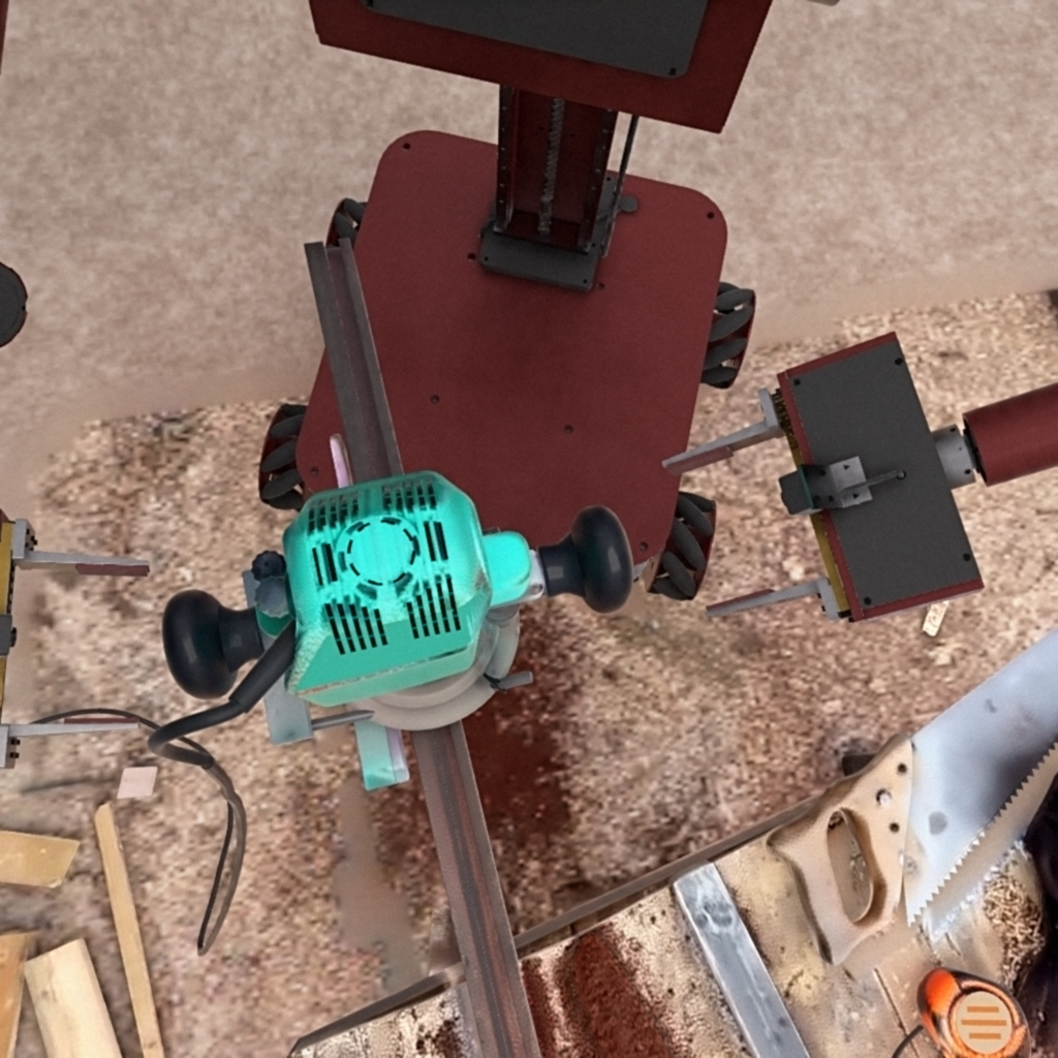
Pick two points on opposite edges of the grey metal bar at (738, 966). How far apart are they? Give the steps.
True span ≈ 3.9 cm
Edges: (715, 978), (759, 956)
Span in the image = √((759 - 715)² + (978 - 956)²) = 49 px
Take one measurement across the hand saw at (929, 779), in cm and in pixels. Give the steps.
True span ≈ 10.7 cm
Edges: (894, 734), (979, 843)
Span in the image = √((979 - 894)² + (843 - 734)²) = 138 px
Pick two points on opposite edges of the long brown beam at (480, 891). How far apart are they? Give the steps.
True span ≈ 3.8 cm
Edges: (448, 900), (500, 887)
Span in the image = √((500 - 448)² + (900 - 887)²) = 54 px
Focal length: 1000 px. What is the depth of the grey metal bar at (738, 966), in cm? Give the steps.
Distance from the camera = focal length × true span / span in the image = 1000 × 3.9 / 49 = 79.6 cm
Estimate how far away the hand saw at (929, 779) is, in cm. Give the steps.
Distance from the camera = focal length × true span / span in the image = 1000 × 10.7 / 138 = 77.5 cm
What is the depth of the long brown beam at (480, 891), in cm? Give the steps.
Distance from the camera = focal length × true span / span in the image = 1000 × 3.8 / 54 = 70.4 cm
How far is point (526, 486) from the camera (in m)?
1.405
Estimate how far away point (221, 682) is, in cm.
60.6
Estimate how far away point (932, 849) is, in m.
0.783
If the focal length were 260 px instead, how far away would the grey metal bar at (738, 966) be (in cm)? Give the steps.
Distance from the camera = focal length × true span / span in the image = 260 × 3.9 / 49 = 20.7 cm
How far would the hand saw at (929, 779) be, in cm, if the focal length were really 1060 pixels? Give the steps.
Distance from the camera = focal length × true span / span in the image = 1060 × 10.7 / 138 = 82.2 cm
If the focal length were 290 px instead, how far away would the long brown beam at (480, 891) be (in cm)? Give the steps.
Distance from the camera = focal length × true span / span in the image = 290 × 3.8 / 54 = 20.4 cm
